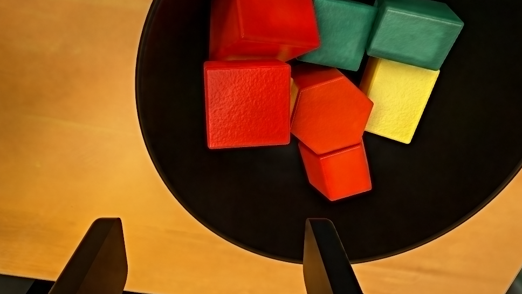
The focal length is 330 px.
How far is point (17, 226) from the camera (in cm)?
24.0
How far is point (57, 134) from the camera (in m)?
0.213
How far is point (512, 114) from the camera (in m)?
0.147
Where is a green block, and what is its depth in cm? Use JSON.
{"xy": [407, 25], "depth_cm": 14.2}
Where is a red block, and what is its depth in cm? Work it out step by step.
Position in the image: (235, 96)
Endpoints: (246, 59), (250, 146)
Size in the image = √((250 - 246)² + (146 - 59)²) = 87 px
Actual size ≈ 3.8 cm
Distance from the camera = focal length × actual size / size in the image = 330 × 3.8 / 87 = 14.4 cm
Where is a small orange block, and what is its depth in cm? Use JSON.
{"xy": [348, 176], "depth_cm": 16.7}
